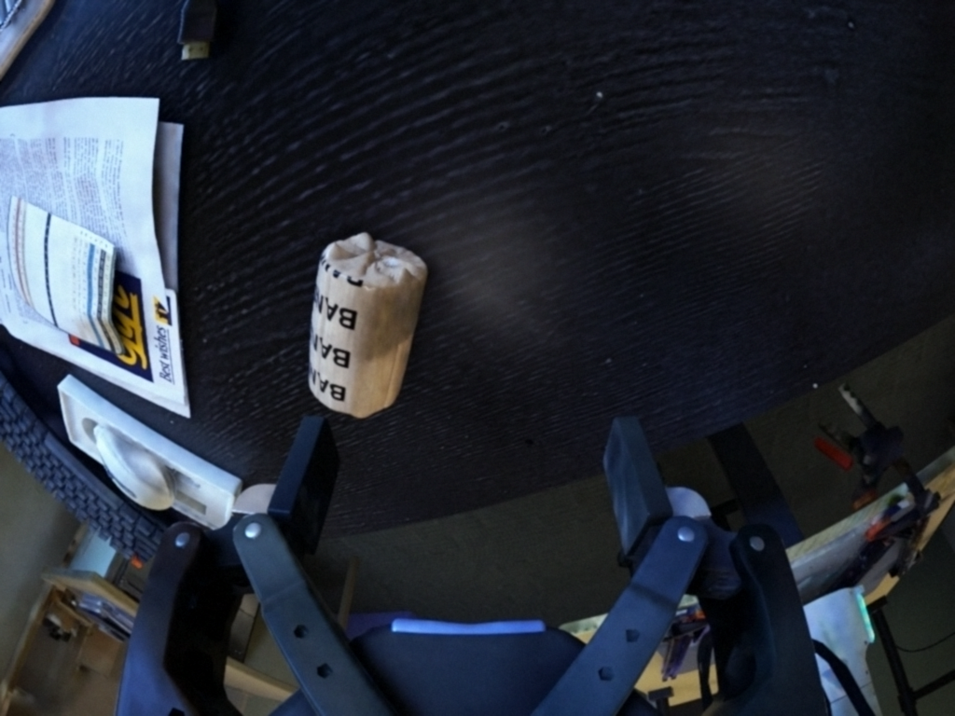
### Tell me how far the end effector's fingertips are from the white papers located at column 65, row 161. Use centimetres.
29.9cm

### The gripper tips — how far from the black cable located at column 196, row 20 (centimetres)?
21.9cm

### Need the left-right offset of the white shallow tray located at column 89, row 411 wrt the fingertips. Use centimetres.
Left by 34.9cm

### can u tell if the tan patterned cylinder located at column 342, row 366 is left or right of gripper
Left

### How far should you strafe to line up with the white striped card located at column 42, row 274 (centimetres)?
Left by 32.6cm

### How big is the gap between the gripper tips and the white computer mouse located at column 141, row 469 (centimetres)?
32.4cm

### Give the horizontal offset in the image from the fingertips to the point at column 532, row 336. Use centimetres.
Right by 3.2cm

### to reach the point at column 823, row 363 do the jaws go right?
Yes

